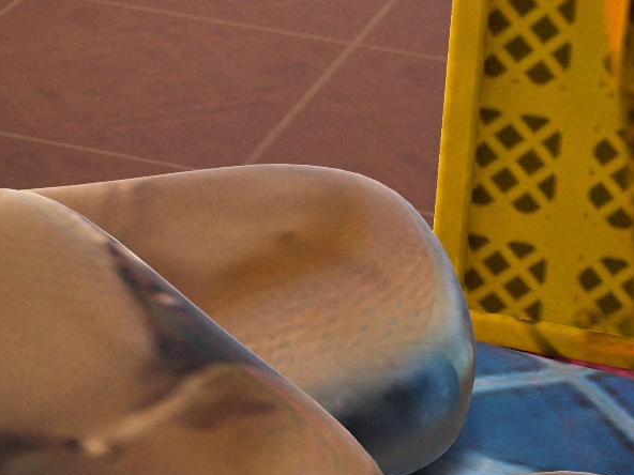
Operator: Which one's further back, the point at column 101, row 303 or the point at column 543, row 265?
Robot: The point at column 543, row 265.
Operator: Which one's further back, the point at column 361, row 196 or the point at column 451, row 75?
Robot: The point at column 451, row 75.
Operator: Estimate the distance from the camera to the point at column 506, row 337. A rough figure will do.
Robot: 1.3 metres.
Operator: Depth to the point at column 632, row 139, please. A rough figure will do.
Robot: 1.3 metres.
Operator: Range to the point at column 476, row 190? A rough figure will do.
Robot: 1.3 metres.
